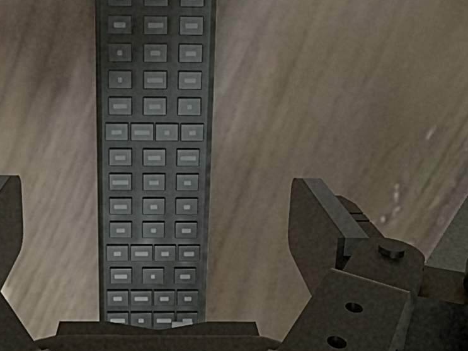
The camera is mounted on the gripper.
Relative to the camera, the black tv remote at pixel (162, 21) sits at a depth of 178 millimetres.
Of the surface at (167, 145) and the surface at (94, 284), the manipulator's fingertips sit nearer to the surface at (167, 145).
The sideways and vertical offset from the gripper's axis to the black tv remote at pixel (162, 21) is 2 millimetres to the right and 48 millimetres up.
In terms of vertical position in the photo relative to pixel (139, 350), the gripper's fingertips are further up.
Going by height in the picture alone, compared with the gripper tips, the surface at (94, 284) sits lower.
